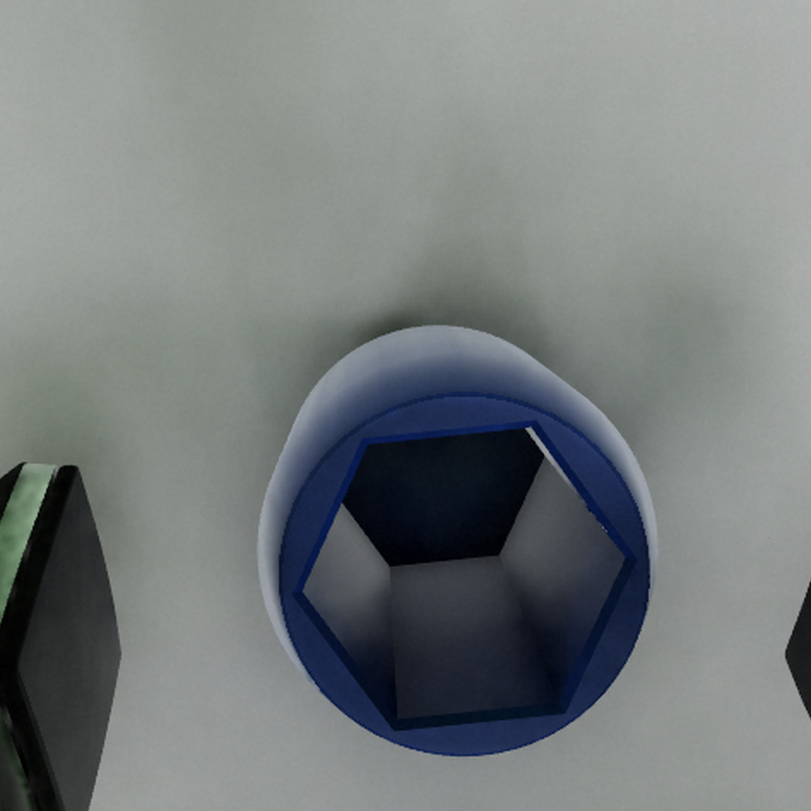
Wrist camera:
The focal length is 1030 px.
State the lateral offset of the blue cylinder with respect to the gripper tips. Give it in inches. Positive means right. 0.6
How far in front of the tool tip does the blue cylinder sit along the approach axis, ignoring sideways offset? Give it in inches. 0.3
